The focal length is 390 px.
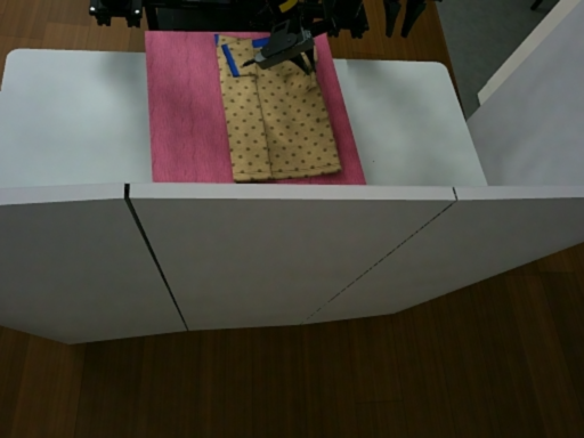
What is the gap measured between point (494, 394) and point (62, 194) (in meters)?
1.741

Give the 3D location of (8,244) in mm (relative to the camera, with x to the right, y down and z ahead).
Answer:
(-354, 32, 487)

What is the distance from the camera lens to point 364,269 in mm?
793

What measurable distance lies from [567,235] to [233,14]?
127.0 centimetres

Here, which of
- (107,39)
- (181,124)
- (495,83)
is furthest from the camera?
(495,83)

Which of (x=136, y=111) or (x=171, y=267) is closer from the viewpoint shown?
(x=171, y=267)

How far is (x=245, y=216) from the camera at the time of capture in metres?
0.490

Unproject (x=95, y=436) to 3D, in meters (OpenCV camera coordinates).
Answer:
(-0.653, 0.721, 1.294)

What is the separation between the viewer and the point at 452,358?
1.604 metres

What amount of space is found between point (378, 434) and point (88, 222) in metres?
1.381

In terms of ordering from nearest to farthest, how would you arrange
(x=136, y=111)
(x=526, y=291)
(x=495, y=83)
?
(x=136, y=111) < (x=526, y=291) < (x=495, y=83)

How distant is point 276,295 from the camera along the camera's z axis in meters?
0.977

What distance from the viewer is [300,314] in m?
1.291

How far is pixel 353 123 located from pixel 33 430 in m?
1.398

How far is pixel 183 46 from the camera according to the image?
92.0 centimetres

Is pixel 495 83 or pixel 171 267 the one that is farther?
pixel 495 83

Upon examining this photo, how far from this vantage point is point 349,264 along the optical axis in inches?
29.25

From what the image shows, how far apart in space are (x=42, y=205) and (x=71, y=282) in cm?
31.8

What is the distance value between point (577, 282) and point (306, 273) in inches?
67.50

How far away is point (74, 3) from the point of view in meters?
1.969

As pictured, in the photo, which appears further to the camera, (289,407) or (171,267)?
(289,407)

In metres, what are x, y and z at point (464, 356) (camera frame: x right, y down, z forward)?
(0.716, 0.570, 1.617)

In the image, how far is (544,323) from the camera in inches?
68.45
